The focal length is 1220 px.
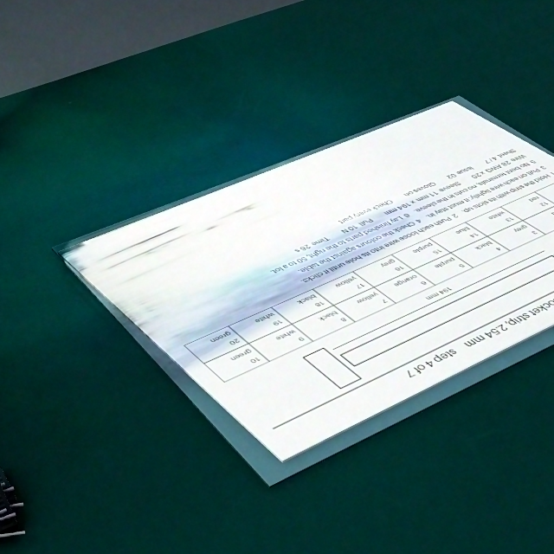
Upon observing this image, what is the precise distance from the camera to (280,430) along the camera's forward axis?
594 mm

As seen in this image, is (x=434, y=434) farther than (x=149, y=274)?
No

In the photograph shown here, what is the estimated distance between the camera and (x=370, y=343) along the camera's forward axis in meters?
0.642

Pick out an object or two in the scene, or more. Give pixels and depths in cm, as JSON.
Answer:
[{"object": "white paper sheets", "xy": [369, 238], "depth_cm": 71.3}]

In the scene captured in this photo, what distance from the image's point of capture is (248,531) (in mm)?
550

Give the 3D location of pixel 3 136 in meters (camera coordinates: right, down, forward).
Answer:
(-0.184, -0.095, 0.817)

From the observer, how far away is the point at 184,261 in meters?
0.700

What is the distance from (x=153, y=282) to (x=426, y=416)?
178mm

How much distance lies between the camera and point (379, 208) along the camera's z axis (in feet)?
2.417

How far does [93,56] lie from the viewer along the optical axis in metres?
2.436

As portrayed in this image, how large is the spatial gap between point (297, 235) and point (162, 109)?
0.178 metres

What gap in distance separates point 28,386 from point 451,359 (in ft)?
0.720

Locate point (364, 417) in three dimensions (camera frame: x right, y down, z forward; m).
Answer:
(0.043, 0.069, 0.599)

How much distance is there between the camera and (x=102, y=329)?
0.661m

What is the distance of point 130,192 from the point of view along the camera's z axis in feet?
2.501

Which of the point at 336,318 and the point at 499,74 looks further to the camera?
the point at 499,74

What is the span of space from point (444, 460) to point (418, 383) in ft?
0.162

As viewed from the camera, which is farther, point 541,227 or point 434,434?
point 541,227
